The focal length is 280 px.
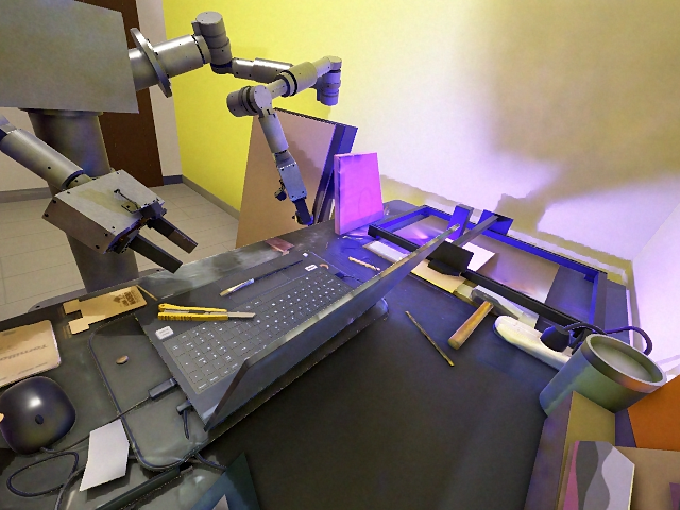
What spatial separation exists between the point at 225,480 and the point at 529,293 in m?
0.771

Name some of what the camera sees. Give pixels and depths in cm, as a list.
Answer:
- black laptop tray [158, 420]: 32.7 cm
- green cylindrical container [610, 380]: 37.7 cm
- rectangular framed panel [515, 271]: 85.2 cm

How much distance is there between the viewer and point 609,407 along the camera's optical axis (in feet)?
1.273

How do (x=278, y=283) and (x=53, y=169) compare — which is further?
(x=278, y=283)

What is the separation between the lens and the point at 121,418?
321 mm

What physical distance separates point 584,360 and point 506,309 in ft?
0.754

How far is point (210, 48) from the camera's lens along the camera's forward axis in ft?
2.676

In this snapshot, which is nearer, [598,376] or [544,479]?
[544,479]

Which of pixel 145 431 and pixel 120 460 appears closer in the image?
pixel 120 460

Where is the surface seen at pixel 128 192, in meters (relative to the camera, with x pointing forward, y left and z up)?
(0.449, 0.352, 0.102)

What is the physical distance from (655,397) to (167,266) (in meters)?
0.678

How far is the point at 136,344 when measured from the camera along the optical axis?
0.407 meters

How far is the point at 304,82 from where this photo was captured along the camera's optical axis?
2.382ft

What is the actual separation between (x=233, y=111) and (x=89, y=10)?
1.227ft

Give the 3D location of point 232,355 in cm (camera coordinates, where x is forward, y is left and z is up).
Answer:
(40.7, 16.0, -14.7)

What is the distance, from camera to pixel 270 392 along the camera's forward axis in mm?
385

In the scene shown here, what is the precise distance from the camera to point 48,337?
402 mm

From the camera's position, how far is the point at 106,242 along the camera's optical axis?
0.383 metres
